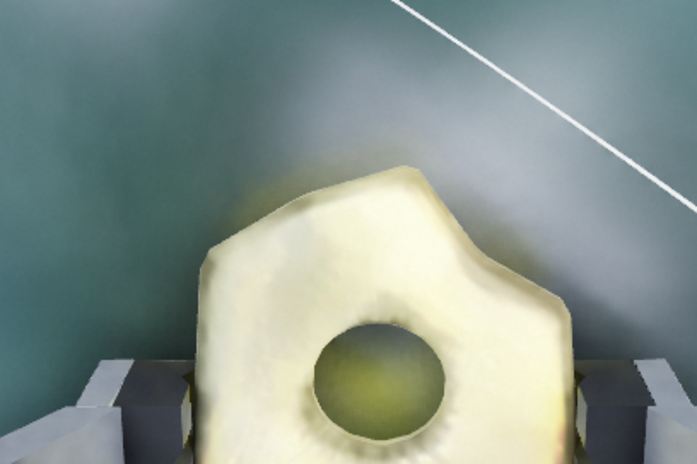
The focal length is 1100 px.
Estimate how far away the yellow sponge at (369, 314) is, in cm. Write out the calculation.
Actual size ≈ 5.3 cm
Edge pixels: (198, 314), (570, 314)
Size in the image = 570 - 198 = 372 px
Depth = focal length × actual size / size in the image = 1100 × 5.3 / 372 = 15.7 cm
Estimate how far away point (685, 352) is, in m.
0.179
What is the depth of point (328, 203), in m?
0.155
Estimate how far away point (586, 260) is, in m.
0.178
